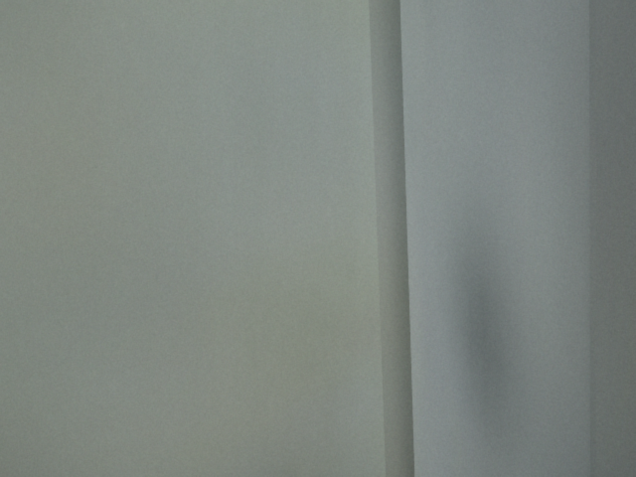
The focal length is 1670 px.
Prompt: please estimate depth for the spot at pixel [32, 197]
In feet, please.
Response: 7.9

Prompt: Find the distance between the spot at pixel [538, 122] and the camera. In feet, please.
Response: 5.8

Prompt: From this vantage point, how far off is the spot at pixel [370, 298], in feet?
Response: 8.4

